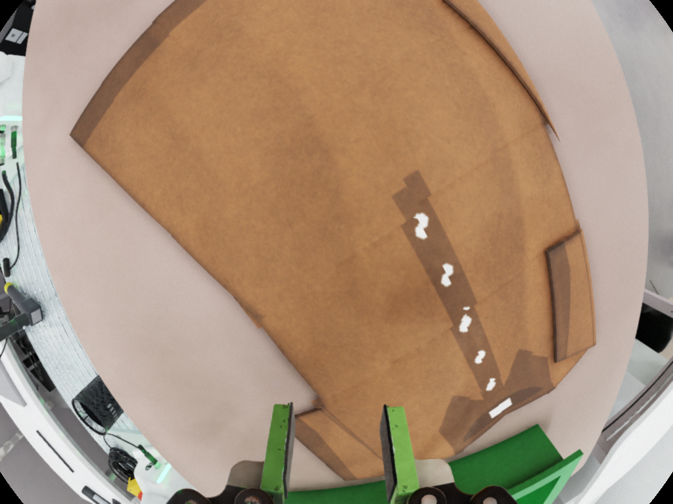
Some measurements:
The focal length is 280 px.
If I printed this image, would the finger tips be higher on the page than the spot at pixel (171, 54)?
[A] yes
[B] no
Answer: [B]
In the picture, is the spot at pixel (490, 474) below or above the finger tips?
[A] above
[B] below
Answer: [B]
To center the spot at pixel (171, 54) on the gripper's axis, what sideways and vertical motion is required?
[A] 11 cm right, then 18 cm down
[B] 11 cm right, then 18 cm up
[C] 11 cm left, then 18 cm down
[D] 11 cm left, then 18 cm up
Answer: [D]
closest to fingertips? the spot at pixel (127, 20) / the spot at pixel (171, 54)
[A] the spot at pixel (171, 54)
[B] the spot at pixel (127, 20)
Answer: [A]
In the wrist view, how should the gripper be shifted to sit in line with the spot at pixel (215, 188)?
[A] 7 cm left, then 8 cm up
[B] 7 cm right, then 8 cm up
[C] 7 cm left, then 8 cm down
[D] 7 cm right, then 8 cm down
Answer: [A]
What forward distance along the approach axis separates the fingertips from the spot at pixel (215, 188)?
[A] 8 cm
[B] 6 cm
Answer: [A]
